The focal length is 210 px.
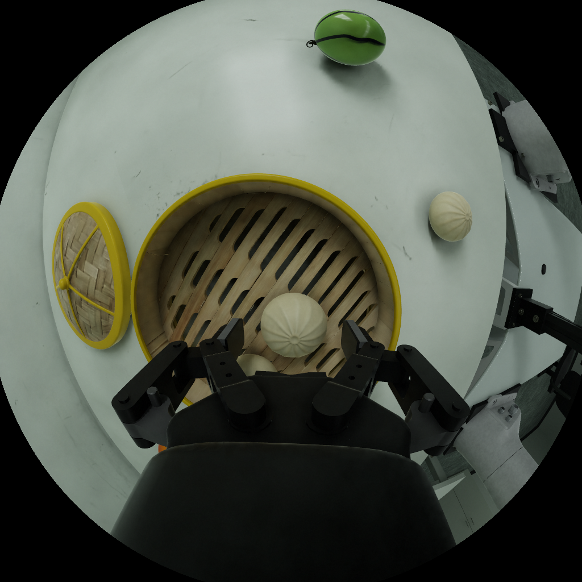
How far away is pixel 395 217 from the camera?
0.18 metres

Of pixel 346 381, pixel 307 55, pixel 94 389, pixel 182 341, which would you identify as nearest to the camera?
pixel 346 381

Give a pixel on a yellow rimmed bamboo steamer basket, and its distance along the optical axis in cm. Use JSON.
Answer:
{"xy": [150, 286], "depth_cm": 16.2}

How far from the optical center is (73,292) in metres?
0.17

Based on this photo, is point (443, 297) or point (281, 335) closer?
point (281, 335)

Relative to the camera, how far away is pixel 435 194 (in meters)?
0.17

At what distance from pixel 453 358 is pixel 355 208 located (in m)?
0.24

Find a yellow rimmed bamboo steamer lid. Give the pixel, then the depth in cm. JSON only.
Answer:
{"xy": [83, 263], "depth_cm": 16.8}

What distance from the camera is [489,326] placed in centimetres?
20.4

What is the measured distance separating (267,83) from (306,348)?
266 mm

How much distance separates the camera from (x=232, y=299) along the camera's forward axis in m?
0.17

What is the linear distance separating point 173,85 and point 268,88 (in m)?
0.13

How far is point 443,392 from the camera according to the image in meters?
0.06

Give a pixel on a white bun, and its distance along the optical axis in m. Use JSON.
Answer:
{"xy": [290, 335], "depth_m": 0.137}

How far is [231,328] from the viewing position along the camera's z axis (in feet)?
0.42

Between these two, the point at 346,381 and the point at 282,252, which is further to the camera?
the point at 282,252

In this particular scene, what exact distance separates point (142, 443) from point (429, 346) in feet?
0.92

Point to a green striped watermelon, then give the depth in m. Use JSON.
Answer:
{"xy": [340, 59], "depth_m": 0.115}

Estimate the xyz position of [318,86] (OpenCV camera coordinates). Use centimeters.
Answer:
(2.9, -21.6, 14.5)

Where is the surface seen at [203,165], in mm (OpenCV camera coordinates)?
(-87, -126, 171)

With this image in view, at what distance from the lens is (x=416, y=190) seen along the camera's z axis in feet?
0.56
